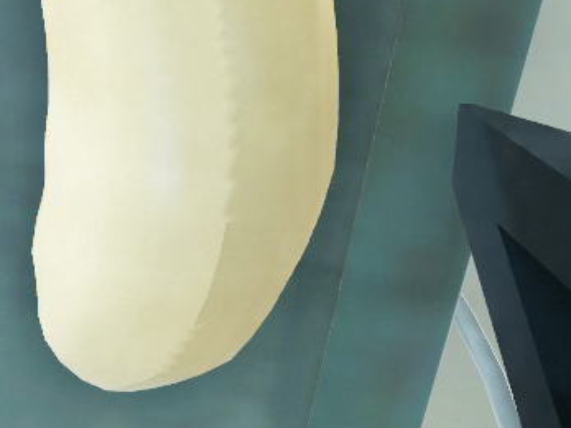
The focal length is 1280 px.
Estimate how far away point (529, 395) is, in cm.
12.2
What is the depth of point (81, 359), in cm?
17.4
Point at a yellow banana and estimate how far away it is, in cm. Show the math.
Pixel: (232, 109)
Edge pixels: (46, 44), (333, 15)
Span in pixels = √((333 − 46)² + (44 − 15)²) = 288 px
Real span ≈ 3.5 cm
Distance = focal length × real span / span in pixels = 1280 × 3.5 / 288 = 15.6 cm
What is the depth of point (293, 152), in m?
0.15
